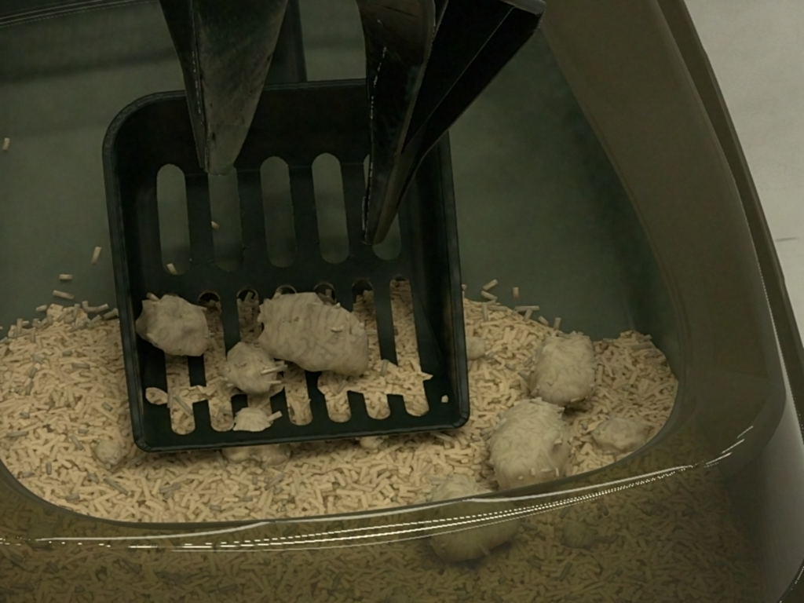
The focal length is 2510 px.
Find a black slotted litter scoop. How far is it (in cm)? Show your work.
Pixel: (135, 157)
Opposite edges: (110, 237), (455, 207)
Apparent size = sqrt((455 - 110)**2 + (237 - 207)**2) = 346 px
Physical size ~ 10.2 cm
Distance from the camera = focal length * physical size / apparent size = 2510 * 10.2 / 346 = 74.0 cm
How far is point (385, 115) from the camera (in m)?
0.646
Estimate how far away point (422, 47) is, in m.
0.619
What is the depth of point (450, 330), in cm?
73.7
